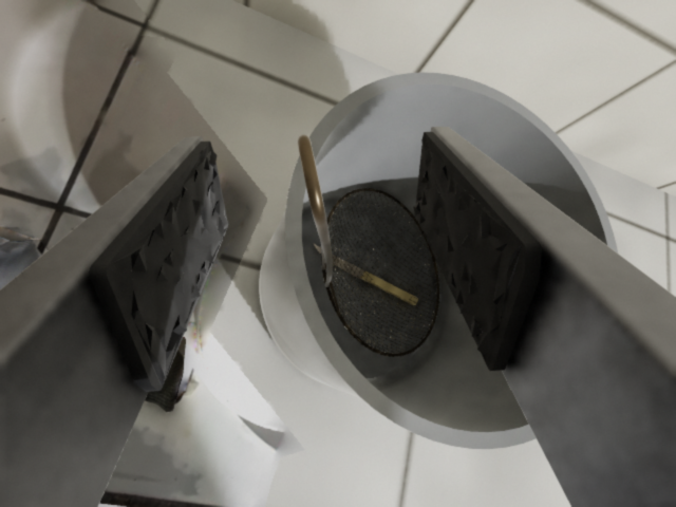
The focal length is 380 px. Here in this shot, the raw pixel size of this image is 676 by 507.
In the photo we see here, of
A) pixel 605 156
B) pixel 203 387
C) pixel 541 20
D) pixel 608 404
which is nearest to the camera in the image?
pixel 608 404

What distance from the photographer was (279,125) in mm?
610

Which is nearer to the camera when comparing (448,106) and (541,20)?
(448,106)

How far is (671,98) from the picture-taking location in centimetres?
62.6

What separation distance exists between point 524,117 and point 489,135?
4.2cm

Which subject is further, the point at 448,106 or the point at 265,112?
the point at 265,112

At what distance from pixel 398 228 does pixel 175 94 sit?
0.404m

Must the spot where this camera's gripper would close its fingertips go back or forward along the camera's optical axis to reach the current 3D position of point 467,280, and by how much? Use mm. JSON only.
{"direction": "back", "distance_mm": 29}

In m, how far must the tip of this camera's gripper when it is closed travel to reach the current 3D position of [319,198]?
0.032

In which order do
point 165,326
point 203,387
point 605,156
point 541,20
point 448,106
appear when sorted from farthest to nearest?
point 605,156
point 541,20
point 203,387
point 448,106
point 165,326

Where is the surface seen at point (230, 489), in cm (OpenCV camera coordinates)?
(-13.8, 30.3, 48.3)

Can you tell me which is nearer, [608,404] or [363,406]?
[608,404]

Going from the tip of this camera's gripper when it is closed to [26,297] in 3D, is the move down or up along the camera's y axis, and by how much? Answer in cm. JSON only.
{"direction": "down", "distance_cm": 2.2}

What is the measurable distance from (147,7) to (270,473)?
0.709 metres

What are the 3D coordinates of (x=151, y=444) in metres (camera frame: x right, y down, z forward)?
(-0.231, 0.237, 0.468)

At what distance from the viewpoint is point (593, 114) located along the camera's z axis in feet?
2.280

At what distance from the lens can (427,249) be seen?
632 mm

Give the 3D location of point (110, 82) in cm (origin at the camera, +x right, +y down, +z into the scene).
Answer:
(-32.8, -24.6, 54.3)

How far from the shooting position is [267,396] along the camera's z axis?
0.519 metres

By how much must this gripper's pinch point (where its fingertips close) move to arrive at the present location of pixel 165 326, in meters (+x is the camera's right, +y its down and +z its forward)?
(-0.022, 0.029, -0.036)

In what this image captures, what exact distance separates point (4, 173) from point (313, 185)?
0.555 metres

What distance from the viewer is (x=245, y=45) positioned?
0.621m

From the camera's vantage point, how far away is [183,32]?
593 millimetres

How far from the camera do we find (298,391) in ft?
1.749

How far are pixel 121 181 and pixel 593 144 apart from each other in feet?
2.837

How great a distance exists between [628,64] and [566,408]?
0.758 m

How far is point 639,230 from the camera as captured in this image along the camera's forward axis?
2.668 feet
